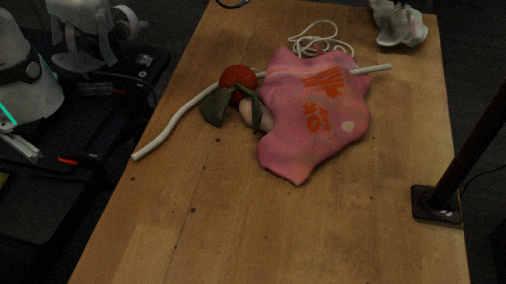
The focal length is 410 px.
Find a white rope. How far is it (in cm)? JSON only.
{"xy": [163, 133], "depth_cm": 79.2}
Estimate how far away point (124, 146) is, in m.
1.91
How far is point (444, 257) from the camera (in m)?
0.64
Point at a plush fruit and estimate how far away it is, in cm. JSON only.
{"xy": [233, 79], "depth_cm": 80.7}
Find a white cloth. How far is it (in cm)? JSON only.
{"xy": [406, 21], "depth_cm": 92.0}
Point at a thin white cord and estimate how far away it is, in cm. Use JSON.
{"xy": [313, 38], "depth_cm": 96.2}
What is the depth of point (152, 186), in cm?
73.1
